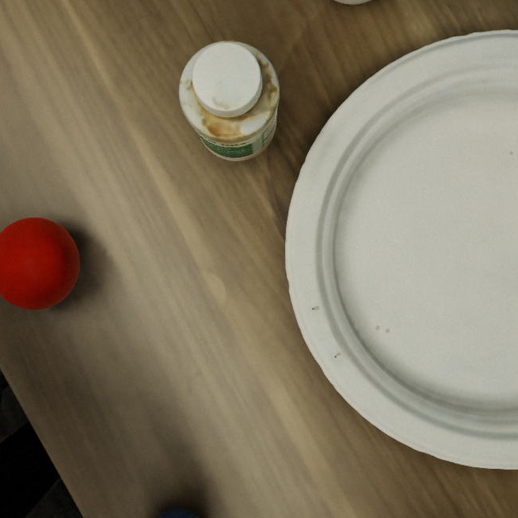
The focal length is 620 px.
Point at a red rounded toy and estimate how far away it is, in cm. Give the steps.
Location: (24, 276)
Edge pixels: (1, 231), (66, 296)
Span in the image = sqrt((66 - 1)**2 + (296 - 231)**2) = 92 px
True span ~ 4.4 cm
Distance from the camera = focal length * true span / span in the image = 620 * 4.4 / 92 = 29.7 cm
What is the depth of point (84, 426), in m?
0.34
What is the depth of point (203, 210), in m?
0.33
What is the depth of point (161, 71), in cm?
33.3
